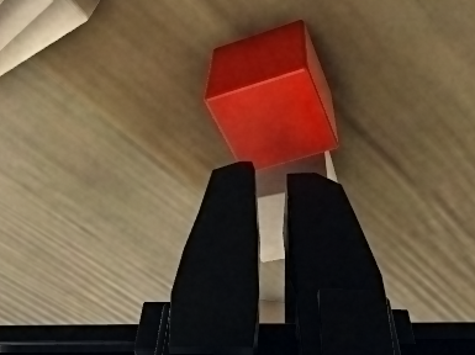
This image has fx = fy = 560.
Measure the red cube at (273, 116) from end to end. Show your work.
Physical size ≈ 3.8 cm
Edge pixels: (247, 37), (289, 161)
Apparent size = √((289 − 247)² + (161 − 37)²) = 131 px
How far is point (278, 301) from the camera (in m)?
0.242
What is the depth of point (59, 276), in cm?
23.3
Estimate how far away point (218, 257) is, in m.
0.102
